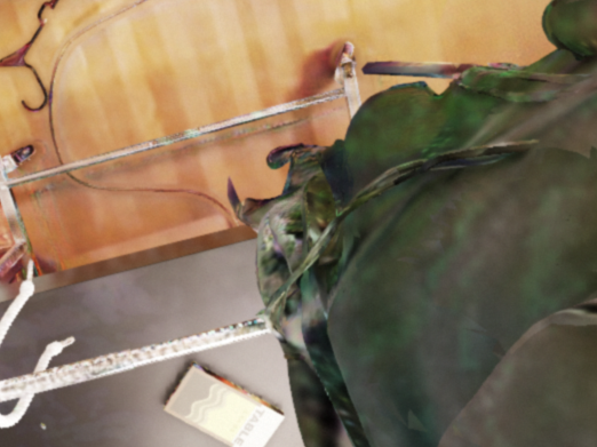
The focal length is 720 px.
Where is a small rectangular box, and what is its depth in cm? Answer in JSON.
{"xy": [196, 398], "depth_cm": 117.2}
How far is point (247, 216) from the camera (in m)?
1.062
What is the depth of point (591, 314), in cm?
29.8
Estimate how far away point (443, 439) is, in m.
0.370
